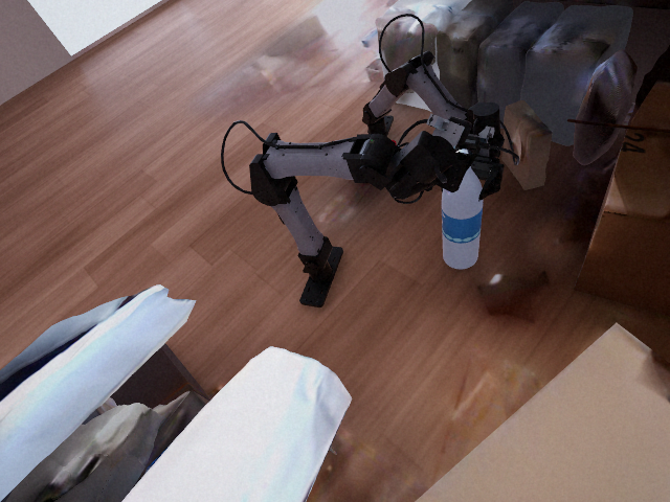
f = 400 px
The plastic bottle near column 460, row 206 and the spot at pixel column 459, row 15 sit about 76.3 centimeters from each other.
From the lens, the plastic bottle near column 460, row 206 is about 88.6 centimeters away.
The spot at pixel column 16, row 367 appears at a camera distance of 79.2 centimeters.
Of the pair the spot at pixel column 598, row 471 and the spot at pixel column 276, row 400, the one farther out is the spot at pixel column 276, row 400.
